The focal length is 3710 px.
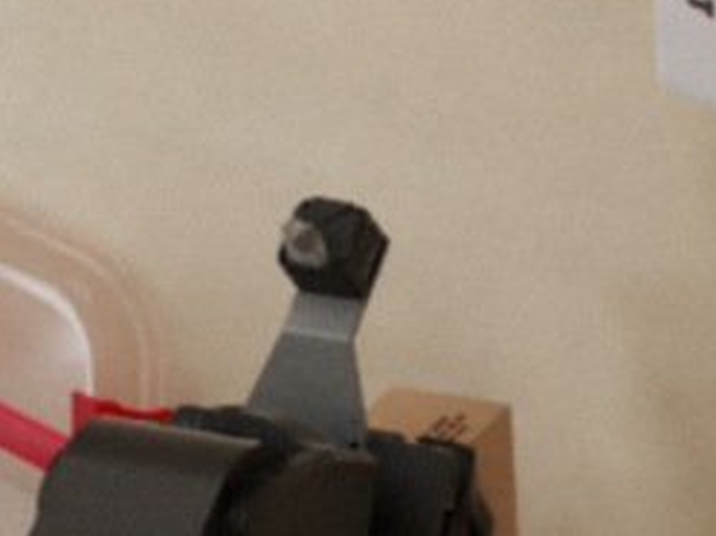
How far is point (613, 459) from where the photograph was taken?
136.6cm

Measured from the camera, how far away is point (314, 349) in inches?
47.59

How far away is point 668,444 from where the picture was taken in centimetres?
134.0

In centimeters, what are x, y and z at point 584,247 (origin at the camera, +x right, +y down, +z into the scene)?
(8.0, -0.7, 130.9)

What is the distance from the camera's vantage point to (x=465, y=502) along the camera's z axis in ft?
3.994

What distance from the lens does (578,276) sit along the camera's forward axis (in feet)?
4.332

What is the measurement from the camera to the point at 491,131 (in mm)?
1308

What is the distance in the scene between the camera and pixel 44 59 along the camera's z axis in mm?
1465

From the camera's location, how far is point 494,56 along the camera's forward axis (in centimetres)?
128.4

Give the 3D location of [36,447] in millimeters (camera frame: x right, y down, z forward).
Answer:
(-134, 75, 1542)

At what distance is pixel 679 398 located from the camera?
1321 mm
